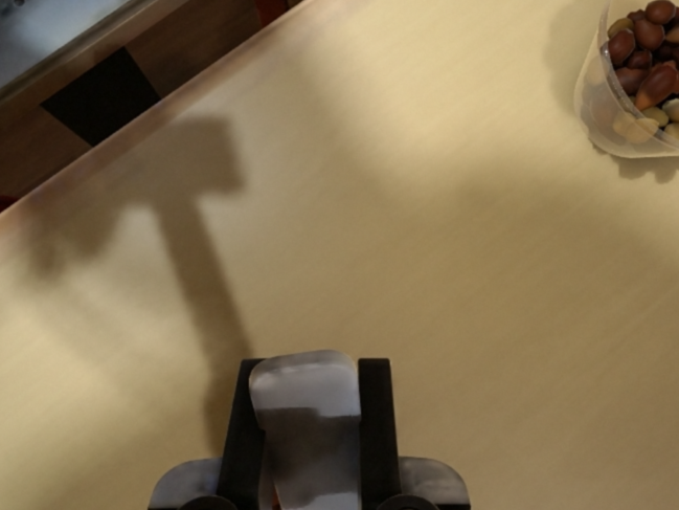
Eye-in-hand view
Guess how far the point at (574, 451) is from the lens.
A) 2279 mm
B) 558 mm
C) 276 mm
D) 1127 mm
C
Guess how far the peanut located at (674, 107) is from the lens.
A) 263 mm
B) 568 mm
A
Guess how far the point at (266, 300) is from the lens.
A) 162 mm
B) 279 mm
B
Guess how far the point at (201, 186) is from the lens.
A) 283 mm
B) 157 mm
A
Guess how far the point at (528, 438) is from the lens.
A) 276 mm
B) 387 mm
A
